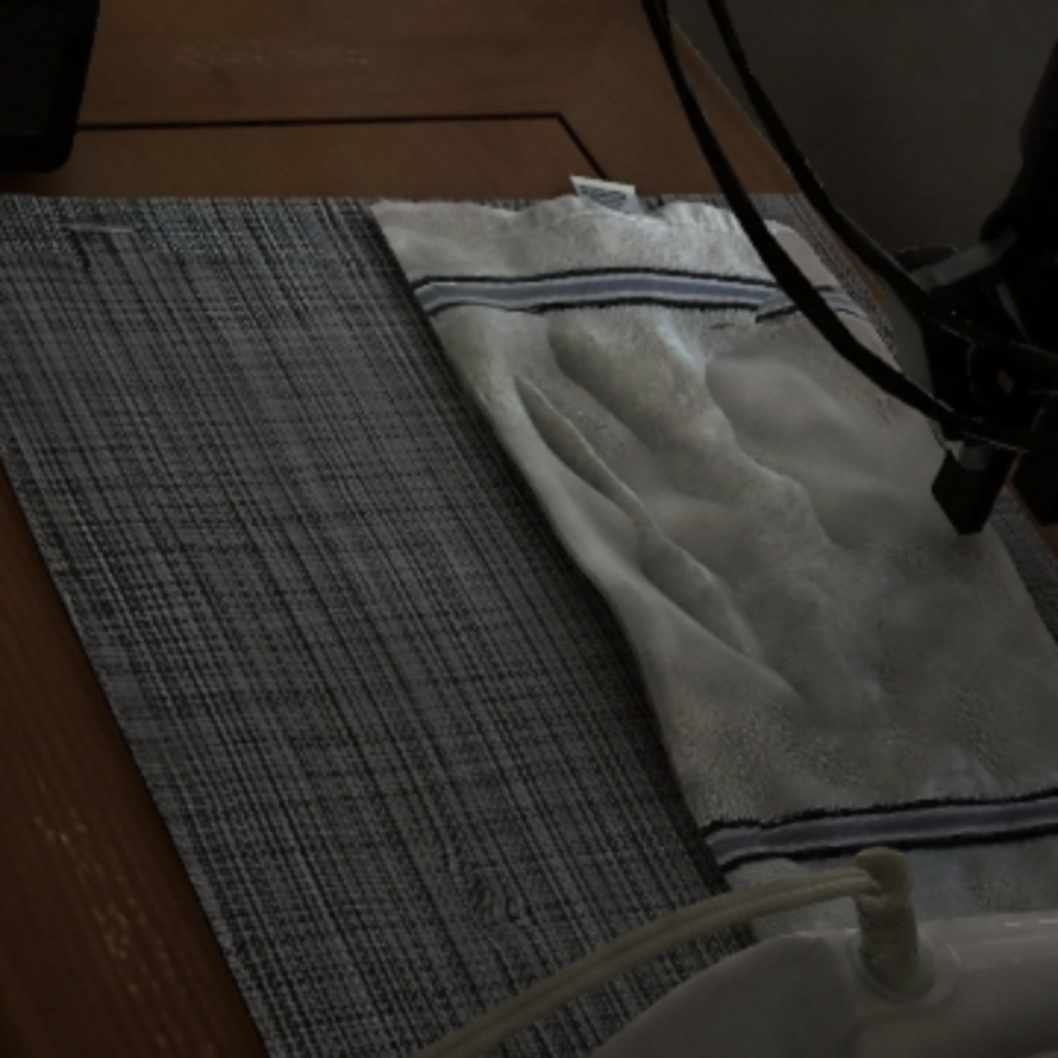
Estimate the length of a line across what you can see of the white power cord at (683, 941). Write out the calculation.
Actual span ≈ 9.2 cm
Edge pixels: (453, 1032), (863, 870)
Span in the image = √((863 − 453)² + (1032 − 870)²) = 441 px
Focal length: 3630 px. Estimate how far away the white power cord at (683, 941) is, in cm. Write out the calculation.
Distance = focal length × actual span / span in the image = 3630 × 9.2 / 441 = 75.7 cm
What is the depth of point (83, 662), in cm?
96.1
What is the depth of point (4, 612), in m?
0.965
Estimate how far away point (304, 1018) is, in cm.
89.0
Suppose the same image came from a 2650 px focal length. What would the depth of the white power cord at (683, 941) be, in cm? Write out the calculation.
Distance = focal length × actual span / span in the image = 2650 × 9.2 / 441 = 55.3 cm
